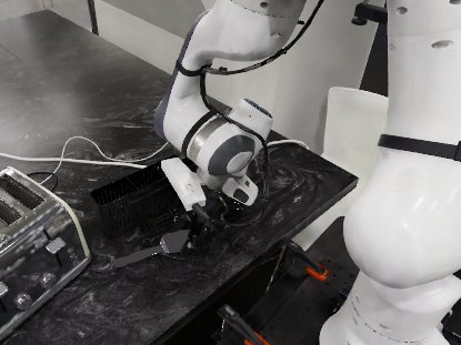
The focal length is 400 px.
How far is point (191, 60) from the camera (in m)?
0.620
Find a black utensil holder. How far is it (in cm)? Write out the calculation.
Pixel: (138, 209)
Endpoints: (130, 174), (153, 227)
Apparent size = √((153 - 130)² + (227 - 174)²) = 58 px
Real size ≈ 13.7 cm
Depth = focal length × real size / apparent size = 400 × 13.7 / 58 = 94.5 cm
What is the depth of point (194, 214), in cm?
83.5
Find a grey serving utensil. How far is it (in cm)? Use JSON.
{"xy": [172, 245], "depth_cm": 88.2}
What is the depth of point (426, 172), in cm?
37.1
